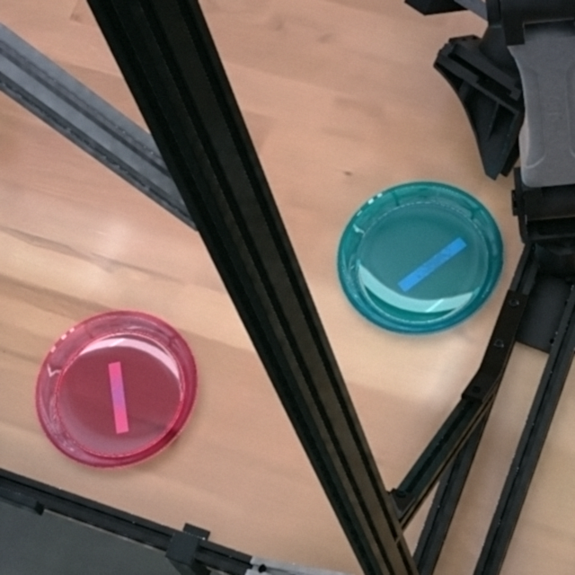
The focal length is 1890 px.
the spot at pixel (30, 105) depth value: 0.88 meters.
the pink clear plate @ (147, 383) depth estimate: 1.78 meters.
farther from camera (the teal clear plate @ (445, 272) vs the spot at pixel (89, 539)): The spot at pixel (89, 539).
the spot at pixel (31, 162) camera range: 1.90 meters.
